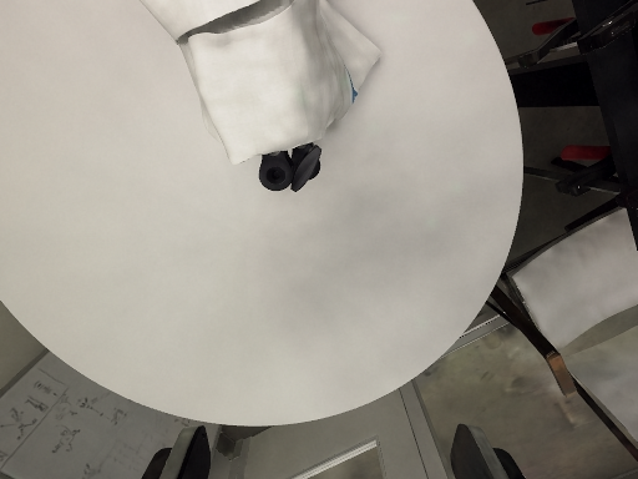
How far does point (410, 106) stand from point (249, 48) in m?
0.320

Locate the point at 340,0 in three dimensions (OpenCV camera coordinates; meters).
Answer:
(0.027, -0.299, 0.394)

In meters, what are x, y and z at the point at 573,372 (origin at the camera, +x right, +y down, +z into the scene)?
(0.780, 0.406, 0.961)

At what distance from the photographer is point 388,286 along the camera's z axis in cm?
56.0

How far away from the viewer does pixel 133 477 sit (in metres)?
1.222

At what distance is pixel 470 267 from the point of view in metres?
0.550

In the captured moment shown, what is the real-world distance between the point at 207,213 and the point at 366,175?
257mm

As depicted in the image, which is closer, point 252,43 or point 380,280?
point 252,43

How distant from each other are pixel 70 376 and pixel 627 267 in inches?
77.04

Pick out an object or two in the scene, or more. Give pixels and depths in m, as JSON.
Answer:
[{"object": "white chair", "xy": [551, 273], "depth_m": 0.899}]

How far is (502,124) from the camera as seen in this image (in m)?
0.458

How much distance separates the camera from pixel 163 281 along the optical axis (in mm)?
541

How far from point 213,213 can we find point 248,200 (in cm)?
6.1

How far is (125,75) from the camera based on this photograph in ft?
1.373

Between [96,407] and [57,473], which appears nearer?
[57,473]

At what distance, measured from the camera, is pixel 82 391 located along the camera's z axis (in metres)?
1.242

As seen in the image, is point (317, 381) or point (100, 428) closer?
point (317, 381)

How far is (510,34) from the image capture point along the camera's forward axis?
40.58 inches
